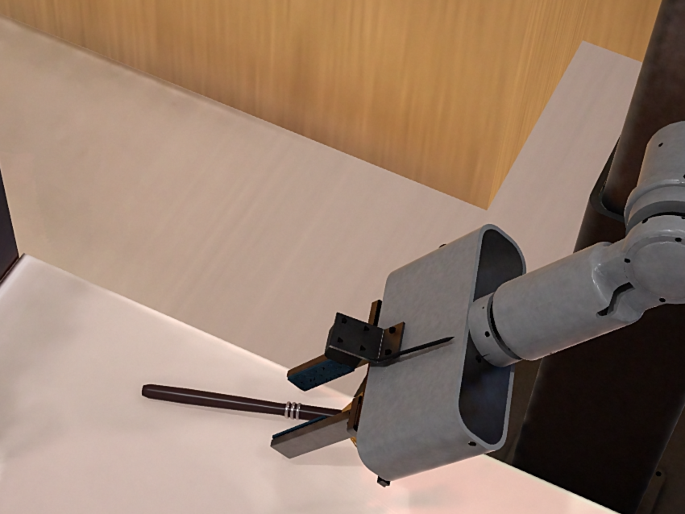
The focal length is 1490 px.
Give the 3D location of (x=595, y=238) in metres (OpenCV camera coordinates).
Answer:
(0.215, -0.016, 1.271)

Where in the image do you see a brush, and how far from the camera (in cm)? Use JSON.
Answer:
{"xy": [307, 413], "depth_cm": 106.8}

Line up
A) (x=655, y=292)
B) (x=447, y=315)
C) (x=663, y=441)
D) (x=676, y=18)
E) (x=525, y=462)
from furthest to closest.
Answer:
(x=525, y=462), (x=663, y=441), (x=676, y=18), (x=447, y=315), (x=655, y=292)

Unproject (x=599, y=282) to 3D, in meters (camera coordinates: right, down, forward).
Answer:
(0.150, 0.015, 0.871)

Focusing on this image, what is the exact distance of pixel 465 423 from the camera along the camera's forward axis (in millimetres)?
898

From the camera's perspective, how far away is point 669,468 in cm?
177.5

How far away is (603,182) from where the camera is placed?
126.7cm

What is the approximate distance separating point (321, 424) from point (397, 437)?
10.0cm

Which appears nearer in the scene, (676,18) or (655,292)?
(655,292)

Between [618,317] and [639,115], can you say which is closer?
[618,317]

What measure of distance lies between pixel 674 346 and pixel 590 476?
26.2 centimetres

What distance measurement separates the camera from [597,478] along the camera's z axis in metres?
1.540

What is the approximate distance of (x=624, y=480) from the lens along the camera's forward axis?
4.987 feet

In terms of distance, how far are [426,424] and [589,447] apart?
0.632m

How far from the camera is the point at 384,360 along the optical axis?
0.971m

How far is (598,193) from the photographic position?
125.9cm

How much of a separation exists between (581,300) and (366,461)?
17.8 cm

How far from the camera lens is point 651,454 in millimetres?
1468
